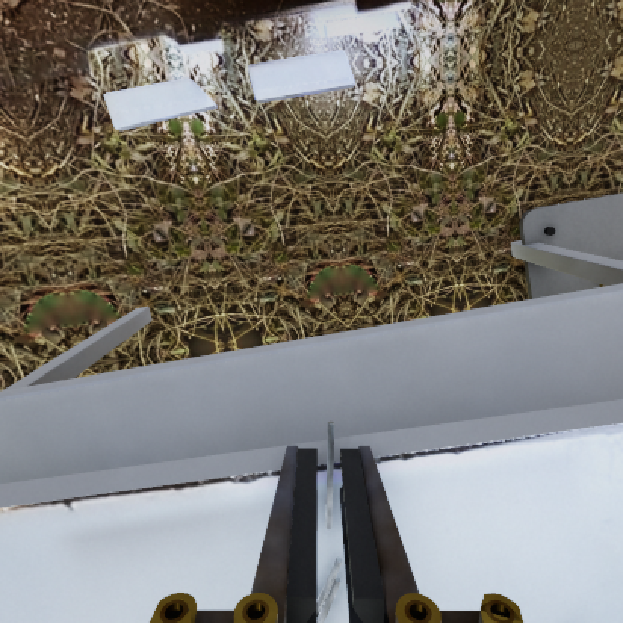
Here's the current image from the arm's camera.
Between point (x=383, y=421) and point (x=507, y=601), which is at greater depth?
point (x=383, y=421)
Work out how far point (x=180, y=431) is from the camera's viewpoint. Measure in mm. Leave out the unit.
385
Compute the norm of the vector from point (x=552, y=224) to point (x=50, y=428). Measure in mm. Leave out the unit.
805
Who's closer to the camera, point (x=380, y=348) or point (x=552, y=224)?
point (x=380, y=348)
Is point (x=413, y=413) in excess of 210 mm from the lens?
Yes
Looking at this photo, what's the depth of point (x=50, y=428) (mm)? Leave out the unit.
387
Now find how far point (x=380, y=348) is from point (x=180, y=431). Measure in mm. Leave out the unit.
176
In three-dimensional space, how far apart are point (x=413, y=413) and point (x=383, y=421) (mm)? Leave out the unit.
25
